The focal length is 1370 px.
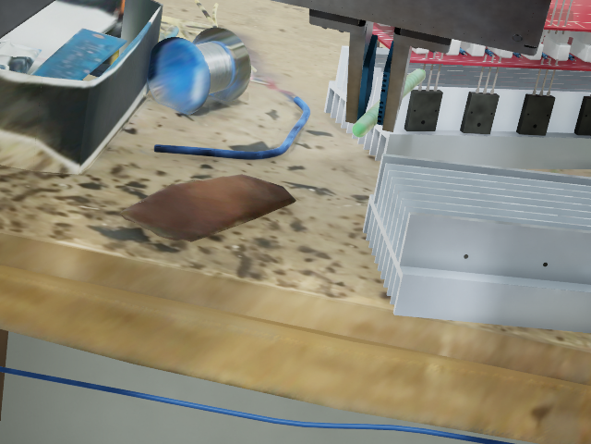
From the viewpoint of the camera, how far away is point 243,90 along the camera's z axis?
3.064 ft

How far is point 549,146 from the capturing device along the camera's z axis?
2.998 feet

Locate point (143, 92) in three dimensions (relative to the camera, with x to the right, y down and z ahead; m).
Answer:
(-0.101, -0.087, 0.913)

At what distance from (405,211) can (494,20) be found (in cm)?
12.3

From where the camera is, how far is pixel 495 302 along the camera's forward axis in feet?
2.25

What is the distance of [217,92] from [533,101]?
216mm

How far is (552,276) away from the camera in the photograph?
69.5 centimetres

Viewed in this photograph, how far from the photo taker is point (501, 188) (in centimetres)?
73.7

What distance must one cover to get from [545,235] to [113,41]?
0.35 meters

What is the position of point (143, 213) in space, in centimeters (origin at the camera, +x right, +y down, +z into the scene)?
(-8.1, -0.5, 72.9)

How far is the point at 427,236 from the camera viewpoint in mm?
677

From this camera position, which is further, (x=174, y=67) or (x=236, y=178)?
(x=174, y=67)

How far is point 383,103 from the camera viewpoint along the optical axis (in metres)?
0.69

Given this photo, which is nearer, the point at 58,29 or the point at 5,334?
the point at 58,29

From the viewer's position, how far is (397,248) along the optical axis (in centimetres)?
69.1

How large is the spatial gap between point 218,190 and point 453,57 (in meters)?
0.19

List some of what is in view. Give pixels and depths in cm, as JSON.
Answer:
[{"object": "small blue circuit board", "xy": [81, 60], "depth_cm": 85.2}, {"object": "silver finned heat sink", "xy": [428, 242], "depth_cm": 67.9}, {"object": "blue wire", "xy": [269, 154], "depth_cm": 85.1}, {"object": "solder spool", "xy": [179, 74], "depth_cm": 90.2}, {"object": "reddish-brown flat slab", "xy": [226, 201], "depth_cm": 76.7}, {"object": "pale green rod", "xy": [363, 129], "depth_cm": 68.4}]

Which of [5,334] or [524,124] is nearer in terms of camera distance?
[524,124]
